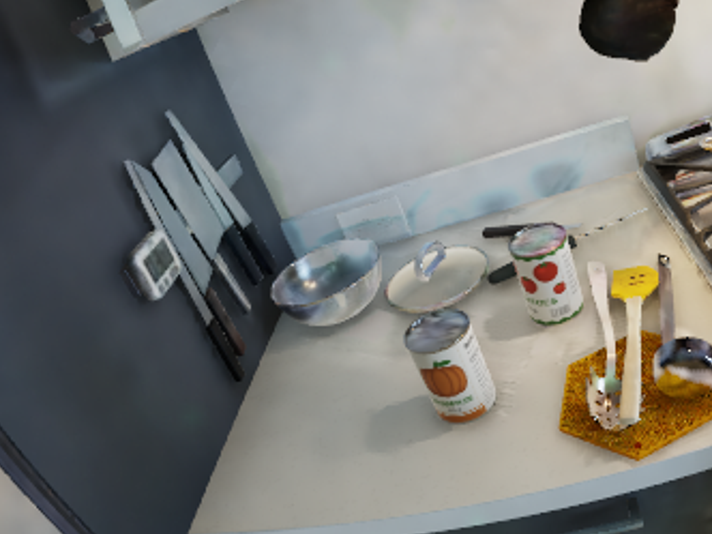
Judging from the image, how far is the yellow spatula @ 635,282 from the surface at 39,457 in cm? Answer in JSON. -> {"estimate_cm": 71.5}
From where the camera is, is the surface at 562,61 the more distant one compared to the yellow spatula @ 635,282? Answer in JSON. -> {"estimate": true}
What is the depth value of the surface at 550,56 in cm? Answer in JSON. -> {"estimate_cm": 94.0}
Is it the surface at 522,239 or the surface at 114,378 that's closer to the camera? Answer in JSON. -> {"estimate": "surface at 114,378"}
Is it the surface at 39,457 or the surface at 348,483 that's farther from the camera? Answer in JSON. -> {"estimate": "surface at 348,483"}
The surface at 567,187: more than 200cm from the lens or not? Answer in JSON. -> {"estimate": false}
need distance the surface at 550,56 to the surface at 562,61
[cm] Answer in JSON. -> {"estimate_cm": 2.4}
